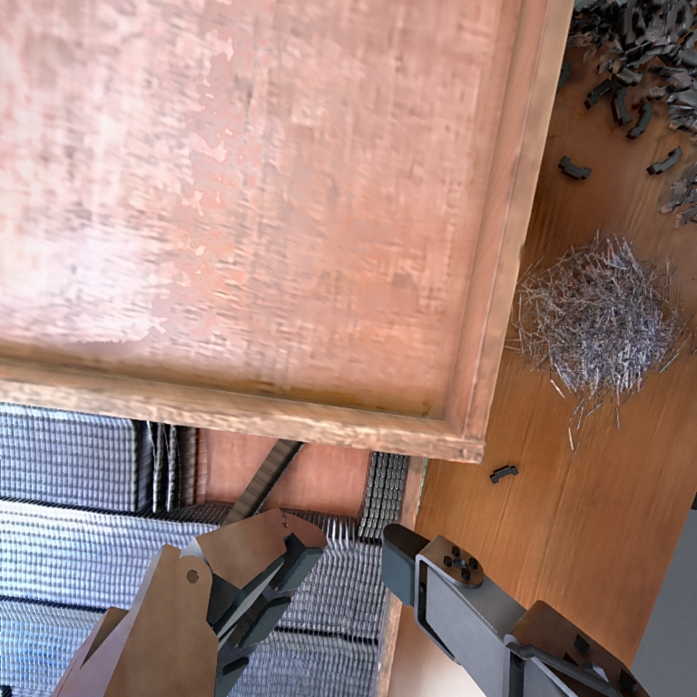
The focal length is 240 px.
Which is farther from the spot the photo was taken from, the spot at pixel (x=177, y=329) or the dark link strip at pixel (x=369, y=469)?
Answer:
the dark link strip at pixel (x=369, y=469)
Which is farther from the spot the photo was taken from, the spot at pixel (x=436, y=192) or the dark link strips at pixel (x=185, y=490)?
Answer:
the dark link strips at pixel (x=185, y=490)
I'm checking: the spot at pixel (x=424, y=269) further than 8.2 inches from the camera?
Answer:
no
